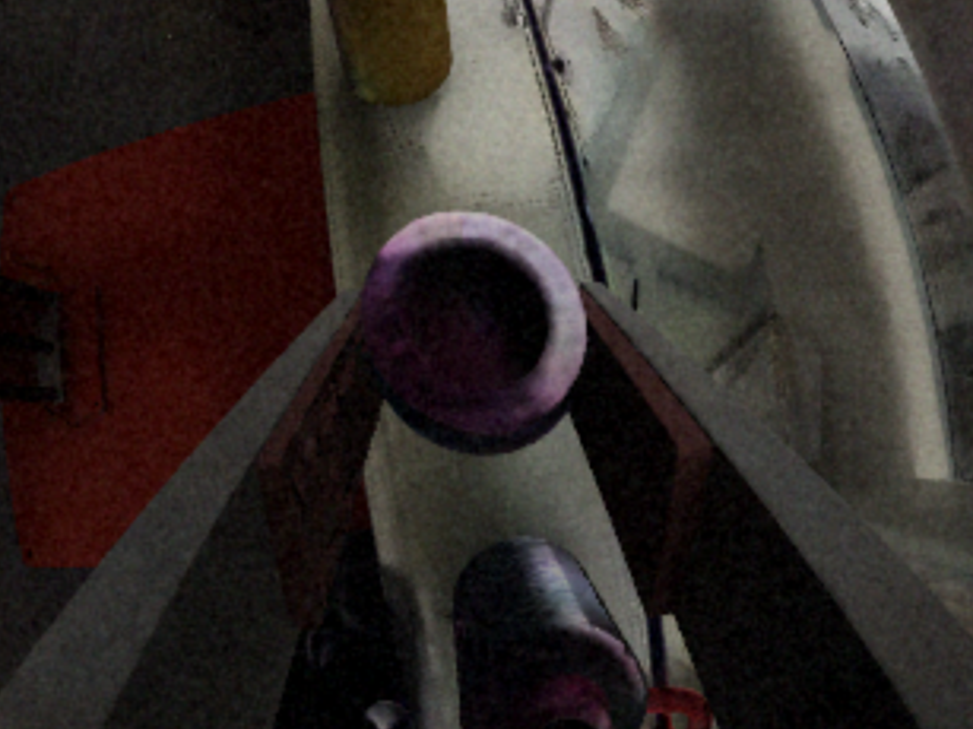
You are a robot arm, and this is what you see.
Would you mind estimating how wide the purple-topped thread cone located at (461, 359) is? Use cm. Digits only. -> 2.2
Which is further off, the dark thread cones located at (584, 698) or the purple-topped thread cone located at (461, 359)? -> dark thread cones
